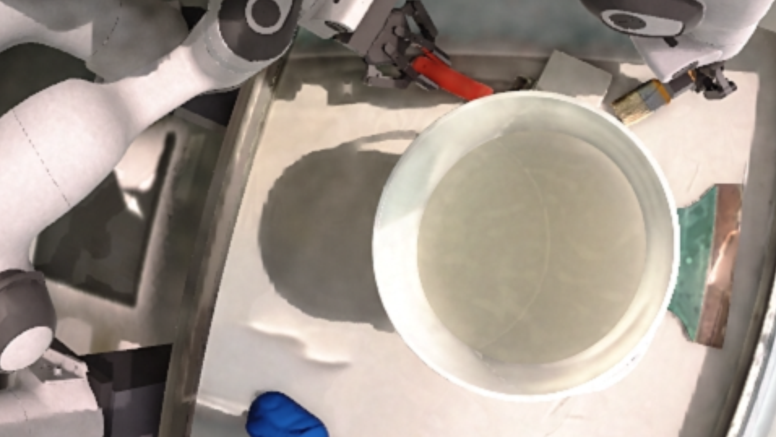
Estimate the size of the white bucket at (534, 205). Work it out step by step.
Real span ≈ 25.1 cm
Opposite edges: (525, 91), (525, 400)
Span in the image = 400 - 91 = 309 px
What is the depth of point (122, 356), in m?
0.79
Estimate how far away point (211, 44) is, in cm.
47.3
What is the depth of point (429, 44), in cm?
65.1
